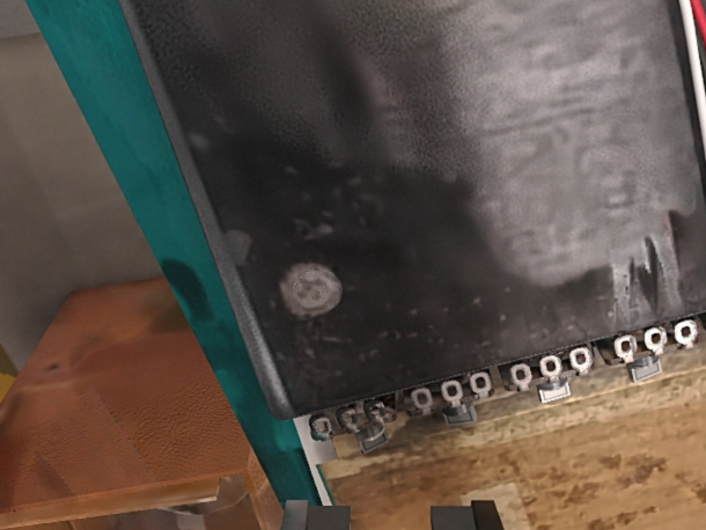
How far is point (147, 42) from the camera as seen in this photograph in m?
0.124

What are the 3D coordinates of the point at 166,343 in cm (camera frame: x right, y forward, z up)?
(-18.5, 87.0, -7.8)

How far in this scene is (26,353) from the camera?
42.07 inches

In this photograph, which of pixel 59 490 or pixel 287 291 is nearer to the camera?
pixel 287 291

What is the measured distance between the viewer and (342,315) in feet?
0.466

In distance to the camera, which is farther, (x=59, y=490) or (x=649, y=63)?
(x=59, y=490)

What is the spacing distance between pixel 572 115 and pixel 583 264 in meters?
0.024

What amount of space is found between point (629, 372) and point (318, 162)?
0.072 metres

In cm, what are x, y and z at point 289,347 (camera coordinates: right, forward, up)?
(-1.0, 14.5, -1.4)

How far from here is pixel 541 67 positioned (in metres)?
0.126

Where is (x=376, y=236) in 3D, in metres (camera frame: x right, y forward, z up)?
(0.004, 0.136, 0.004)

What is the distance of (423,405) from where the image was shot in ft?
0.486

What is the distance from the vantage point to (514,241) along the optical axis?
137 millimetres

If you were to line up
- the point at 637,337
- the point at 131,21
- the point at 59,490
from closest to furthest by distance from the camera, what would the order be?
the point at 131,21, the point at 637,337, the point at 59,490

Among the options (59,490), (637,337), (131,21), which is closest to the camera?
(131,21)

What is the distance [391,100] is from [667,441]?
9.2cm

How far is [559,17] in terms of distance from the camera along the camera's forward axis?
12.3 cm

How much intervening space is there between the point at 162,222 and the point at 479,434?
0.241 feet

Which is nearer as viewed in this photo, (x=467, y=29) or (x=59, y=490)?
(x=467, y=29)

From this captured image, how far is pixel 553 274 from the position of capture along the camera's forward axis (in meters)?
0.139

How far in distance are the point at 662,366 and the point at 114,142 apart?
0.359 feet

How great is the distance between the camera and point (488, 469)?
17.4 centimetres
